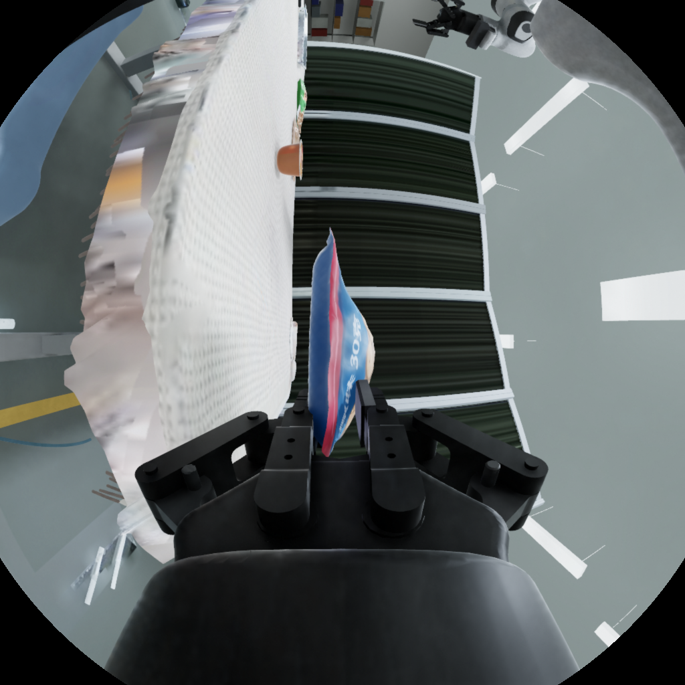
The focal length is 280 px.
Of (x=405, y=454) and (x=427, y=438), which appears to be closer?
(x=405, y=454)

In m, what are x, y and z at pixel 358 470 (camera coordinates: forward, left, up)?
(0.076, -0.005, -0.037)

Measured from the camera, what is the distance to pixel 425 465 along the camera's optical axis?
10.2 cm

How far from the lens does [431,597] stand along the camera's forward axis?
18 millimetres

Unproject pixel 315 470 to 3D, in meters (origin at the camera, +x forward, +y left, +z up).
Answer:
(0.076, 0.008, -0.038)

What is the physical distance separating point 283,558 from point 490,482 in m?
0.07

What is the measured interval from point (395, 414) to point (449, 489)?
0.150 ft

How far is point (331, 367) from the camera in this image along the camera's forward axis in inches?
4.29

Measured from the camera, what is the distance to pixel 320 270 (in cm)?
14.0

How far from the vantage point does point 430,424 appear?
9.9 cm

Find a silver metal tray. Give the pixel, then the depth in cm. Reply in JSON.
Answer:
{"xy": [301, 42], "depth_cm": 49.3}

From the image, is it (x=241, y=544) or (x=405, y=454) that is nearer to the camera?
(x=241, y=544)

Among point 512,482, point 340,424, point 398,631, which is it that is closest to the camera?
point 398,631

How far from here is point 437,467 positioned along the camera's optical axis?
0.328 feet

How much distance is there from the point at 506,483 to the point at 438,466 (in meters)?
0.04

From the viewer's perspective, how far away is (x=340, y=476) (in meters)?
0.07

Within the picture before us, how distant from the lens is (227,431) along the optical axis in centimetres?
9.4

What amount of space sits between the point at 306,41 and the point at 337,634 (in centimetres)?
123.2
